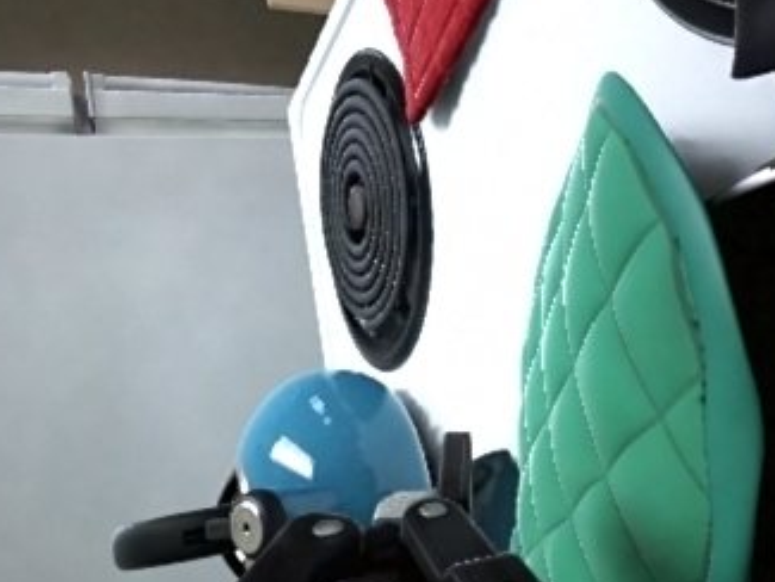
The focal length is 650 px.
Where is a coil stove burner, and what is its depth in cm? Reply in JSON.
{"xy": [385, 211], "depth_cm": 46.5}
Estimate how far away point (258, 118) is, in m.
0.897
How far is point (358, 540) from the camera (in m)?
0.112
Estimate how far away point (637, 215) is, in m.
0.150
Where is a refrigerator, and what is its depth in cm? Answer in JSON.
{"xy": [211, 98], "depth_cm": 87.3}
